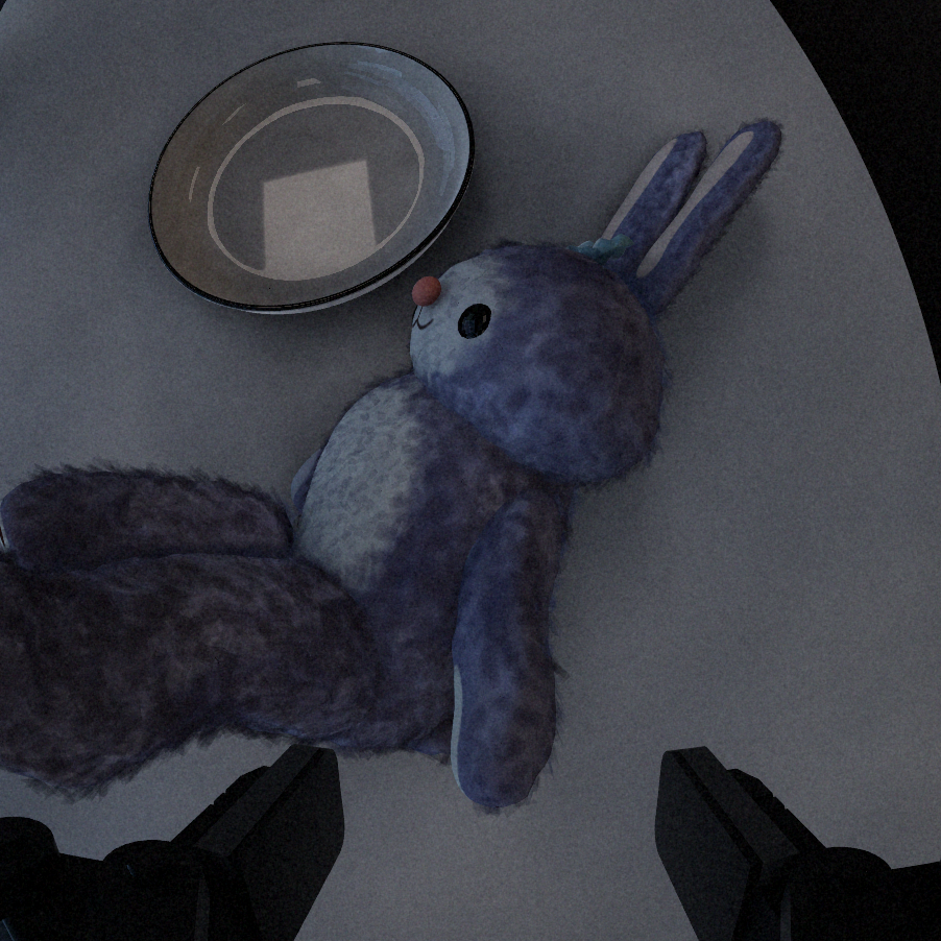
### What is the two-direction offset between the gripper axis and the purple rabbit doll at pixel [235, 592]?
In gripper coordinates, pointing the fingers straight at the purple rabbit doll at pixel [235, 592] calls for a shift of 7.2 cm to the left and 2.8 cm up.

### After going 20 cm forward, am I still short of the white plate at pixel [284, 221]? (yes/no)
No.

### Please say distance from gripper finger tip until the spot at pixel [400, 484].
Around 11.1 cm, I'd say.

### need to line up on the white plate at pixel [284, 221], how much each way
Approximately 12.1 cm to the left and 20.4 cm up.

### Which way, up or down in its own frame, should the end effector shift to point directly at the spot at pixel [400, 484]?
In the end effector's frame, pointing straight at the spot at pixel [400, 484] requires the gripper to move up.

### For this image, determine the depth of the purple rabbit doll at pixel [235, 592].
Roughly 12.8 cm from the viewpoint.

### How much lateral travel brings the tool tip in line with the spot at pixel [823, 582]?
About 19.4 cm to the right, I think.

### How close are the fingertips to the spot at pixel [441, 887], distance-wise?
It's 25.3 cm.

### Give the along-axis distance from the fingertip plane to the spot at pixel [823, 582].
Estimated 20.4 cm.

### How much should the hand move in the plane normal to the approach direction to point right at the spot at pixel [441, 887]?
Aligning the claw with the spot at pixel [441, 887] in the gripper's frame takes 3.7 cm to the left and 17.5 cm down.

